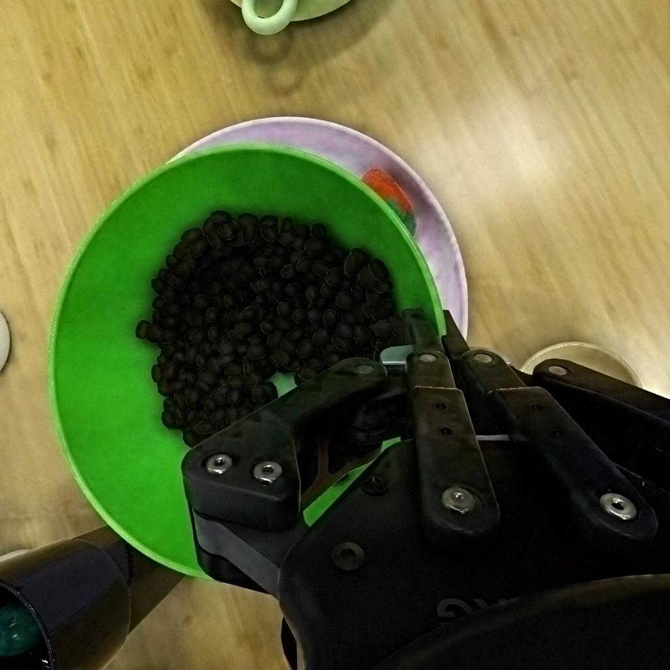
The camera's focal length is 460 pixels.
[request] Of the spot at 146,187 and the spot at 332,74, which lies nearer to the camera?
[reply] the spot at 146,187
[request] camera to the spot at 561,16 longer than camera to the spot at 246,261? Answer yes or no.
[reply] yes
[request] What distance separates the spot at 572,250 from the camera? No need to be exact.
[reply] approx. 27 cm
[request] From the viewpoint of this shot, is the spot at 428,37 under 47 cm away? Answer yes or no.
[reply] yes
[request] What distance separates the spot at 468,134 from the camera? No need to be exact.
[reply] approx. 28 cm
[request] Please estimate how far the spot at 468,134 lies from the spot at 561,16. No need to be exact.
[reply] approx. 8 cm
